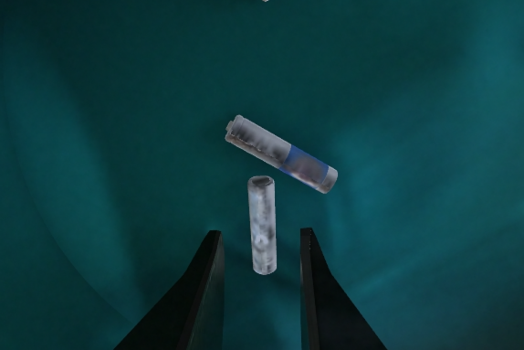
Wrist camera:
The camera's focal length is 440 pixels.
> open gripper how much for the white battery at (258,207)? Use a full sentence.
The span of the white battery at (258,207) from edge to edge is 1.0 centimeters.
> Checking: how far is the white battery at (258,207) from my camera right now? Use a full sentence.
From the lens, the white battery at (258,207) is about 17.0 centimeters away.
